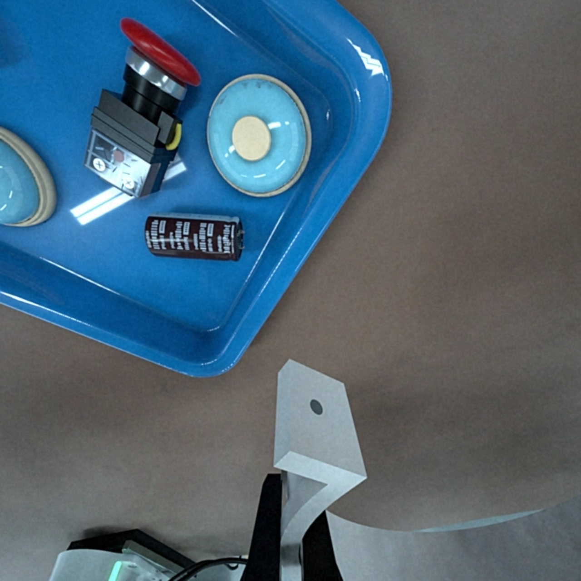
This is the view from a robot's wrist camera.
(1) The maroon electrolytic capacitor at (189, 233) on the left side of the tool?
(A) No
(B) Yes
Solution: B
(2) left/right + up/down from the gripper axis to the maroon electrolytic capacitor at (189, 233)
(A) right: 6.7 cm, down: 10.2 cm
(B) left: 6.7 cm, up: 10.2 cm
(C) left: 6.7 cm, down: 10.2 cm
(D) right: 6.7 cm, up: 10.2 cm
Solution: B
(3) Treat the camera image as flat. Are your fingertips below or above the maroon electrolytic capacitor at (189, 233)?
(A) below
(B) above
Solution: A
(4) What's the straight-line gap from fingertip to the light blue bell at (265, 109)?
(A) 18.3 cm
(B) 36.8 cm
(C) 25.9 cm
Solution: A
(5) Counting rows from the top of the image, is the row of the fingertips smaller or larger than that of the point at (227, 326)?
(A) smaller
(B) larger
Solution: B
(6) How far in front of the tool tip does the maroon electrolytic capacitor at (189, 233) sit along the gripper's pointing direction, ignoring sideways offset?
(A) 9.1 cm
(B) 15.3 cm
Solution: A
